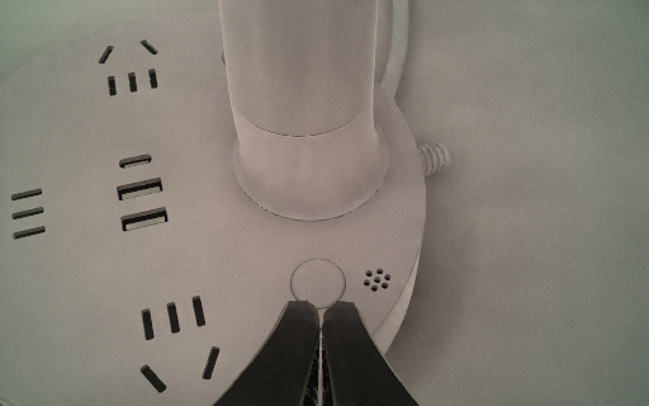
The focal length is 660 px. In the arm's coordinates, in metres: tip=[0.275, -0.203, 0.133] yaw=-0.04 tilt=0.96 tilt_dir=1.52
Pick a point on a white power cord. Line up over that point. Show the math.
White power cord: pixel (396, 72)
Going straight down, the gripper lands: below the image
Offset right in the image ≈ 0.025 m
Offset up in the image ≈ 0.131 m
Image right, in the arm's axes = (cos(yaw), sin(yaw)) = (cos(-0.04), sin(-0.04)) = (0.999, -0.040)
Image up, in the arm's axes = (-sin(yaw), cos(yaw)) = (0.040, 0.999)
Move = offset right × image right + offset up × image up = 0.025 × (0.999, -0.040) + 0.131 × (0.040, 0.999) = (0.030, 0.130) m
Target = tip + move = (0.275, -0.203) + (0.030, 0.130) = (0.305, -0.073) m
Distance to move = √(0.030² + 0.130²) = 0.133 m
Lined up to begin with (within 0.02 m)? 0.133 ≥ 0.02, so no
